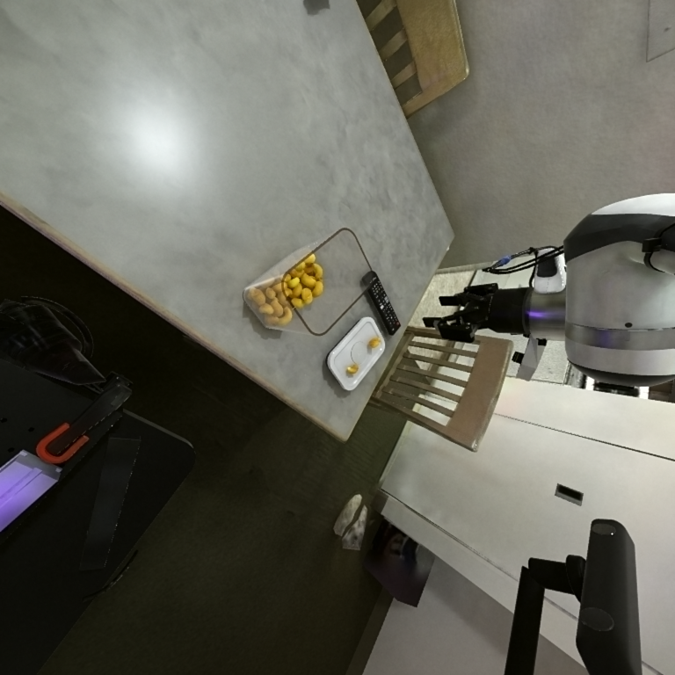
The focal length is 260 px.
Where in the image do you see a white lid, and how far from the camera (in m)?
[355,344], 0.581 m

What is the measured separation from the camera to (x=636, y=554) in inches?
43.44

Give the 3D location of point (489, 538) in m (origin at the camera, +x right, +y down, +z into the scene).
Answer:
(0.806, 1.062, 1.390)

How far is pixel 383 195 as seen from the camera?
2.142ft

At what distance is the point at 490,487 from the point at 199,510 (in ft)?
5.093

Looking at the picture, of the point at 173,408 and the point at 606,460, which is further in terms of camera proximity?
the point at 606,460

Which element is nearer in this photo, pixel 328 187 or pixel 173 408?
pixel 328 187

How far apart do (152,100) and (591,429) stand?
7.099 ft

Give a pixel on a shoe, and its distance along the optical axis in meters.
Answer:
(352,541), 1.655 meters

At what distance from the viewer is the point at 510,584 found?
1.245m

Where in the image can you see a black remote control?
(384, 312)

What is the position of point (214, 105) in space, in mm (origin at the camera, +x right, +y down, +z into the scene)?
(-189, -355, 402)

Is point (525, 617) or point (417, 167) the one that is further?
point (417, 167)

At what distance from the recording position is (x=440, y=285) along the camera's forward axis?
2271mm

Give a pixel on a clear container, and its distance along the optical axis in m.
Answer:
(275, 312), 0.387 m

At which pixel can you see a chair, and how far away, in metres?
(439, 41), 0.589 metres

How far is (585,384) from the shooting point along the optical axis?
5.641 ft

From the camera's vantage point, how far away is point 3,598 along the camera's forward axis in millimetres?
320

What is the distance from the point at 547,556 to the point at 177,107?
2.014 m

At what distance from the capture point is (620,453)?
52.45 inches

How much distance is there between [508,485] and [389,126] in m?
1.815

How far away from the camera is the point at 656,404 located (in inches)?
54.48
